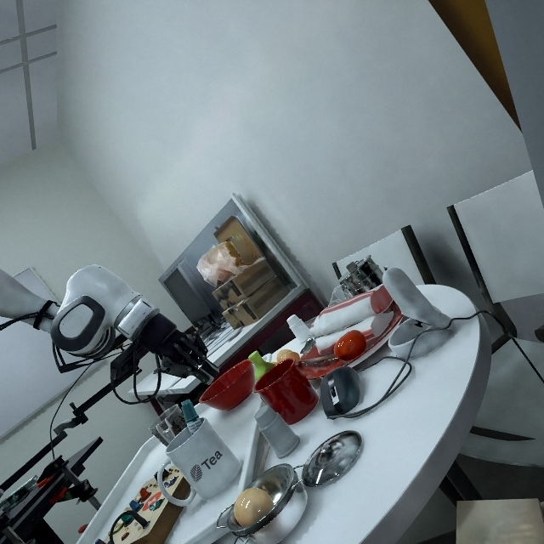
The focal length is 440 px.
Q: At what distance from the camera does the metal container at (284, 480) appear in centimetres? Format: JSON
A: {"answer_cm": 55}
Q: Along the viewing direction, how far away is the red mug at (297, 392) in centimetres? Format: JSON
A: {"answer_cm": 73}
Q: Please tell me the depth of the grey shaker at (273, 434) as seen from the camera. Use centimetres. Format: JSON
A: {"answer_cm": 65}
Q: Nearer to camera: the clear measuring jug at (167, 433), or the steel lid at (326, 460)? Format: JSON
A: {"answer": "steel lid"}
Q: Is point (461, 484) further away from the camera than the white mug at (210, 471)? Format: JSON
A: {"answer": true}
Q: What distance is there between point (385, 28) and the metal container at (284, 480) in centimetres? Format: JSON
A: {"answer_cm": 119}
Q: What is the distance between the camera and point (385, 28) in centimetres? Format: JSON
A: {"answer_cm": 122}
